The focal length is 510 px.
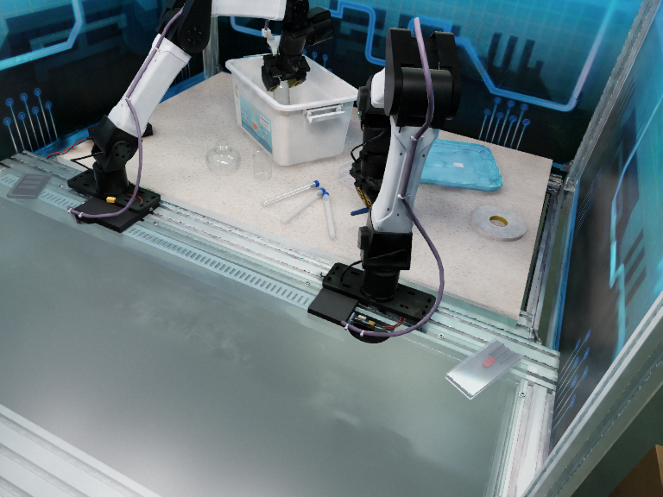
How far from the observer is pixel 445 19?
1373 mm

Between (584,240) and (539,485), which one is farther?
(584,240)

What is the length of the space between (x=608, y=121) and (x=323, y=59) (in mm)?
826

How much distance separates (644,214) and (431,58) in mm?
356

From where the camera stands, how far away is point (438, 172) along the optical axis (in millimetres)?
1314

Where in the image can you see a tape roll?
(480, 215)

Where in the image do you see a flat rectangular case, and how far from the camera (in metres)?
(469, 370), 0.809 metres

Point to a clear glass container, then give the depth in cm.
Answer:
[223,156], 118.6 cm

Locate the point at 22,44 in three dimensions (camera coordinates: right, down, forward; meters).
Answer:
(-0.682, -0.451, 1.125)

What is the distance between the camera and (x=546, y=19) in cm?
127.5

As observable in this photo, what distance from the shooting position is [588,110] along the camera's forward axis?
52.87 inches

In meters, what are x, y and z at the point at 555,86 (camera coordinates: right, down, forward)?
(0.593, -0.428, 1.347)

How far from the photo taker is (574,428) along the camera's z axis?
522 mm

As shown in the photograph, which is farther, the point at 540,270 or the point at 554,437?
the point at 540,270

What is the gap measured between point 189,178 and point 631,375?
1.00 m

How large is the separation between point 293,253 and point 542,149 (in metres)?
0.85

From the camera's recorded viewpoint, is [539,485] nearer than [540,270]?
Yes

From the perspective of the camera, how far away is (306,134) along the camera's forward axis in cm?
123.0

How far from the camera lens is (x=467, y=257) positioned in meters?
1.06

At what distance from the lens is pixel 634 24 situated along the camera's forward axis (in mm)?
1173

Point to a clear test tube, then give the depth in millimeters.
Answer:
(264, 204), 1120 millimeters
